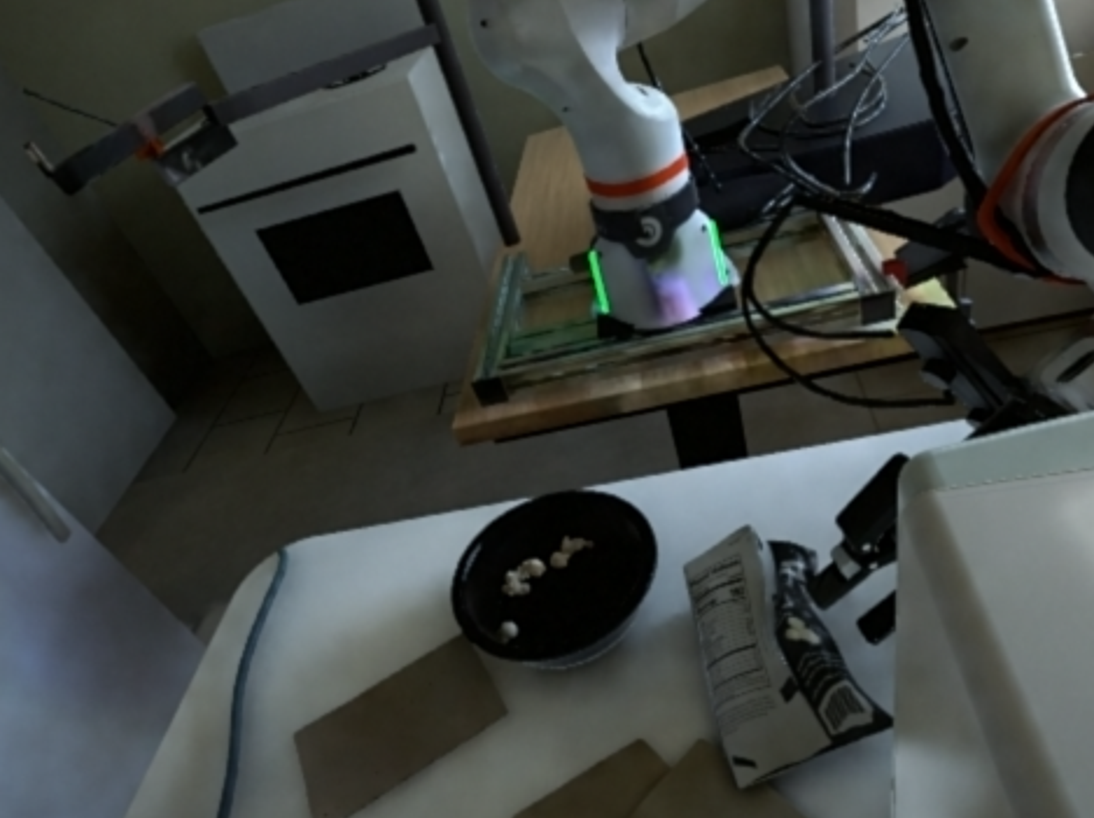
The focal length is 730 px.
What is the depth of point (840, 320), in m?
0.839
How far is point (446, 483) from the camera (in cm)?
209.6
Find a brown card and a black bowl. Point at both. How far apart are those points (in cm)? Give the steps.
Brown card: at (332, 767), depth ≈ 58.5 cm
Black bowl: at (577, 593), depth ≈ 65.0 cm
Offset across the image ≈ 23.3 cm
Depth offset = 65.0 − 58.5 = 6.5 cm
Total distance = √(offset across the image² + depth offset²) = √(23.3² + 6.5²) = 24.2 cm
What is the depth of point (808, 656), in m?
0.489
